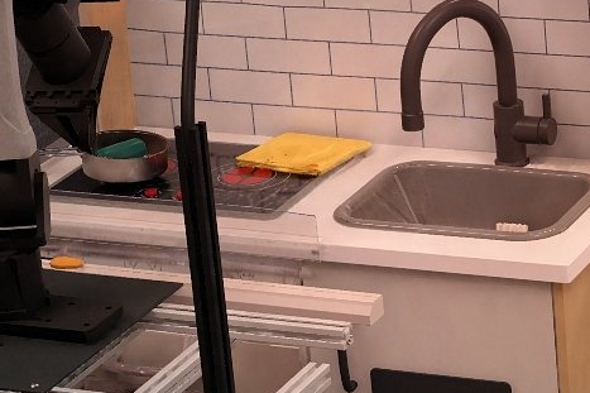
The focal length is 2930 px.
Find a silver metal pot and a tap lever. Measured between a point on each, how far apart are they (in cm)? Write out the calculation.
Silver metal pot: at (154, 159), depth ≈ 300.5 cm
Tap lever: at (545, 132), depth ≈ 296.6 cm
Offset in the image plane ≈ 40.0 cm
Depth offset = 300.5 - 296.6 = 3.9 cm
Straight-line distance = √(offset in the image plane² + depth offset²) = √(40.0² + 3.9²) = 40.2 cm
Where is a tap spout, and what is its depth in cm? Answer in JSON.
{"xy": [413, 58], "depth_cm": 288.6}
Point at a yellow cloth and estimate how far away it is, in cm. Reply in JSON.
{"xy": [292, 153], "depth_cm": 306.0}
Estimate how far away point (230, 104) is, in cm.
316.1
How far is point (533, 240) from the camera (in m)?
2.800
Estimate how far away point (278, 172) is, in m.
3.029
